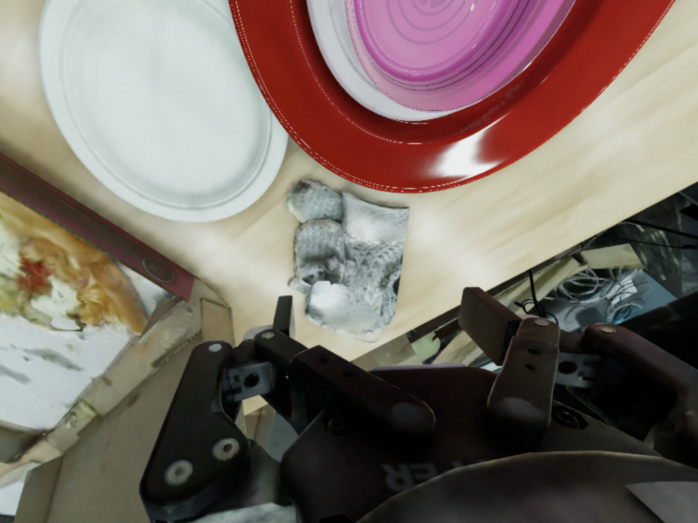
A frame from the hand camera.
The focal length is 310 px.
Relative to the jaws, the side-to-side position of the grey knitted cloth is 1cm left.
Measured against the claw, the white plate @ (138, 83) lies left.
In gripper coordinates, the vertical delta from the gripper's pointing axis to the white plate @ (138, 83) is 11cm up.
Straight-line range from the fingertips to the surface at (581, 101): 21cm.
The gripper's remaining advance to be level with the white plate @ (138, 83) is 9cm.
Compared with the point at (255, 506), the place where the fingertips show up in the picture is higher.
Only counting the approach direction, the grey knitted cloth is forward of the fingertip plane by 13cm.
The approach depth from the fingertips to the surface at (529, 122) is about 10cm.
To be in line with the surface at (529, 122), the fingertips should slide 13cm right.
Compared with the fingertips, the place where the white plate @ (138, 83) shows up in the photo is higher.
